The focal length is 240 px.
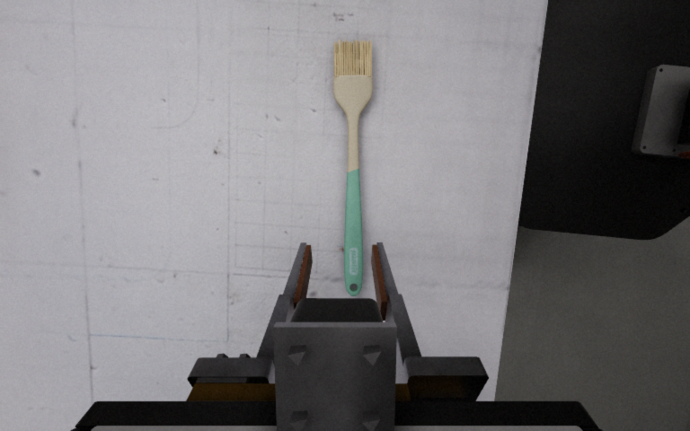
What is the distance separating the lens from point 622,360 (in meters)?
0.877

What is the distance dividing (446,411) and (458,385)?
17 mm

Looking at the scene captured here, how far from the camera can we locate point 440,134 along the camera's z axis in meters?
0.196

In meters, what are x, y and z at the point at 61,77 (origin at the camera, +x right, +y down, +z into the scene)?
(-0.228, -0.111, 0.194)

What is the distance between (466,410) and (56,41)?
349 millimetres

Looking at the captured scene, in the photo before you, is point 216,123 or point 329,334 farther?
point 216,123

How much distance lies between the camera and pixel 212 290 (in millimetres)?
211

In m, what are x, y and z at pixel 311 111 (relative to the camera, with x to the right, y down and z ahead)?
(-0.027, -0.084, 0.195)

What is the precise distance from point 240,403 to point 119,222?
0.218 metres

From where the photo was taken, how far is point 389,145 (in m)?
0.197

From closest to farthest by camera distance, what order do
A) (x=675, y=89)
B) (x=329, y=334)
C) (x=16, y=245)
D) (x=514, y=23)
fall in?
(x=329, y=334) < (x=514, y=23) < (x=16, y=245) < (x=675, y=89)

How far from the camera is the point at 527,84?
0.192 m

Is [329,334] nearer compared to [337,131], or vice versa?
[329,334]

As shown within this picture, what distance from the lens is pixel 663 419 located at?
899 millimetres

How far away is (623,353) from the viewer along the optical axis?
874mm

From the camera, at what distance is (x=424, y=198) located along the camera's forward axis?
20.1 centimetres

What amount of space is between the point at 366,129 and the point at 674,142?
708 mm
